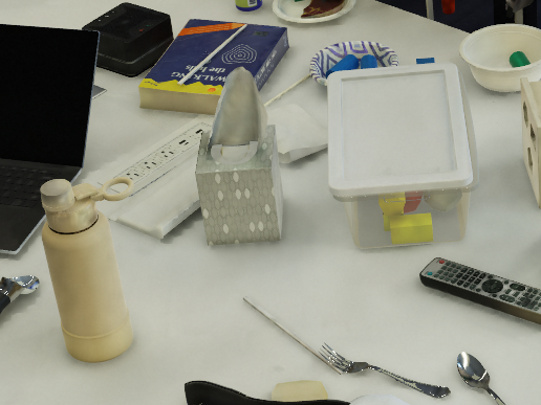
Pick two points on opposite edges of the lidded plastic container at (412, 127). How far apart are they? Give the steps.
Physical size ≈ 19.8 cm
Opposite edges: (328, 134), (465, 123)
Size in pixels = sqrt((465 - 328)^2 + (134 - 123)^2) = 137 px
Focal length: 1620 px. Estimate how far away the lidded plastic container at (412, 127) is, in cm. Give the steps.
Depth = focal length * physical size / size in pixels = 1620 * 19.8 / 137 = 234.1 cm
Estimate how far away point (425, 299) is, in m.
2.200
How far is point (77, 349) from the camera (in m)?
2.159
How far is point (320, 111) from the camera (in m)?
2.651
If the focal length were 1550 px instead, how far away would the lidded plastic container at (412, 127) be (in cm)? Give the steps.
Depth = focal length * physical size / size in pixels = 1550 * 19.8 / 137 = 224.0 cm
